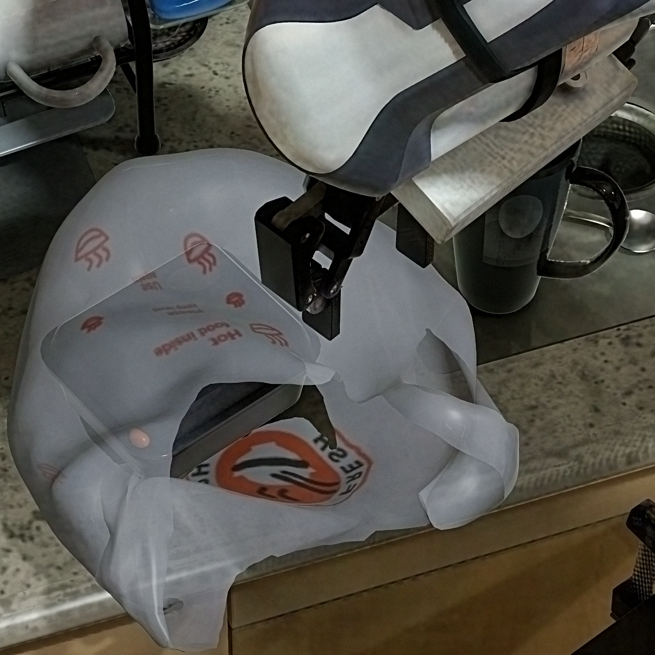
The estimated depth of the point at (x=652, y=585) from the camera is 4.6 ft.
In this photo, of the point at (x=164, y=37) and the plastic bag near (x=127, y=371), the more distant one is the point at (x=164, y=37).
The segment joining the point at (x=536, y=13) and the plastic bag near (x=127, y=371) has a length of 1.7 ft.
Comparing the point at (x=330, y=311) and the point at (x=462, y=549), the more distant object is the point at (x=462, y=549).
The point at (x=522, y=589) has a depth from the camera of 5.1 ft.
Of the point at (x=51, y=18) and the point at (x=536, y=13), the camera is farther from the point at (x=51, y=18).
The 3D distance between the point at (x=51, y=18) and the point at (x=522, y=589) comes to 1.5 ft.
